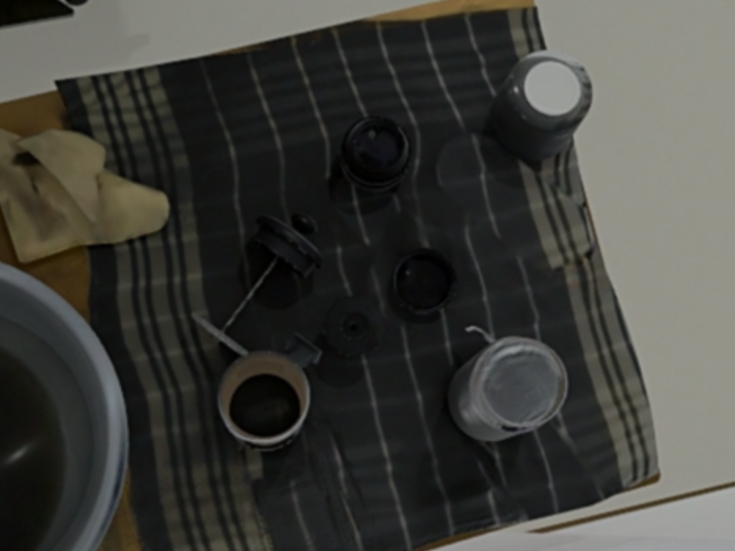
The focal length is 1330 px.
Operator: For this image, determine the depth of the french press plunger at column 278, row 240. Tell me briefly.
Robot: It's about 1.16 meters away.
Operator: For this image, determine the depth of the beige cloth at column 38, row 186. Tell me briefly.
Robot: It's about 1.21 meters away.
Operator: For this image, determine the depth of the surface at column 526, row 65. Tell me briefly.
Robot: It's about 1.19 meters away.
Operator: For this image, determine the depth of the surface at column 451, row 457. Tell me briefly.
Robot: It's about 1.20 meters away.
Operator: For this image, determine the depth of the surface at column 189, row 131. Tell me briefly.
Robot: It's about 1.24 meters away.
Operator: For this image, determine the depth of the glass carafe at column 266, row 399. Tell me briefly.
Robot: It's about 1.19 meters away.
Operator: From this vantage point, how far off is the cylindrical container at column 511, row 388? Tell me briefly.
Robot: It's roughly 1.08 meters from the lens.
